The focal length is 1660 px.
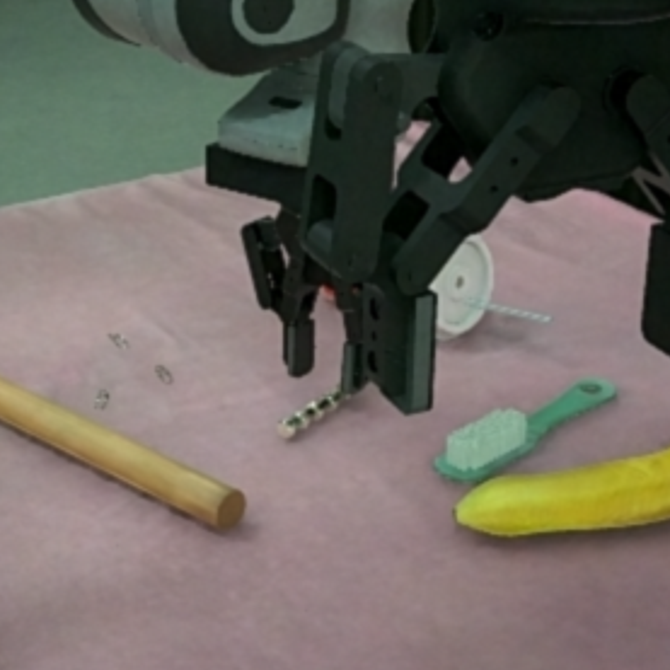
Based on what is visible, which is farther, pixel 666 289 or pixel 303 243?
pixel 666 289

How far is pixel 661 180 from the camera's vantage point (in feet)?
1.56

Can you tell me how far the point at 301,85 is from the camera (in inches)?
39.53

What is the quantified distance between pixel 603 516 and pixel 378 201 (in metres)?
0.57

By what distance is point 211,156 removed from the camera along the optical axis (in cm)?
101.7

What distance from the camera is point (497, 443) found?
104.6 centimetres

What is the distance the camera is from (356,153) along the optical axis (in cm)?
42.4

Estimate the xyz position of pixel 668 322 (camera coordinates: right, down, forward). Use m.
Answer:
(0.101, -0.004, 0.506)

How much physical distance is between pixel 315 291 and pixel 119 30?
22.2 cm

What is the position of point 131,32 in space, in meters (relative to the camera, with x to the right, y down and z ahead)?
(-0.122, -0.181, 0.991)

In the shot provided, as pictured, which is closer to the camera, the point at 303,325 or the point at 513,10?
the point at 513,10

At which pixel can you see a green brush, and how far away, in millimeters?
(472, 446), 1032 millimeters

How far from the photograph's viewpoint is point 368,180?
0.43m

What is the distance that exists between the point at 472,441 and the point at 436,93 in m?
0.62

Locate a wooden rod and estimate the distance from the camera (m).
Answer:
(185,492), 0.987 m

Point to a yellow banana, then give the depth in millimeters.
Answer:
(656, 499), 971 millimeters

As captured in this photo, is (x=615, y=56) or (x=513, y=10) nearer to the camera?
(x=513, y=10)

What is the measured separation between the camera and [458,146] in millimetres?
457

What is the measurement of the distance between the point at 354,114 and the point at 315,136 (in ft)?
0.07

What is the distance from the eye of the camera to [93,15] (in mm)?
1021
